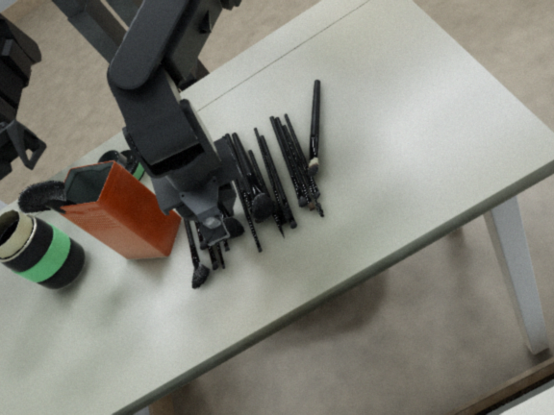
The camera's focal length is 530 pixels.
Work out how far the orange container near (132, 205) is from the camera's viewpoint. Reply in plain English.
I'd say 68.3 cm.

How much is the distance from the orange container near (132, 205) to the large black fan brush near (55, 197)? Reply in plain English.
Somewhere around 9.0 cm.

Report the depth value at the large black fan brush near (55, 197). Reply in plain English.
65.5 cm or so.

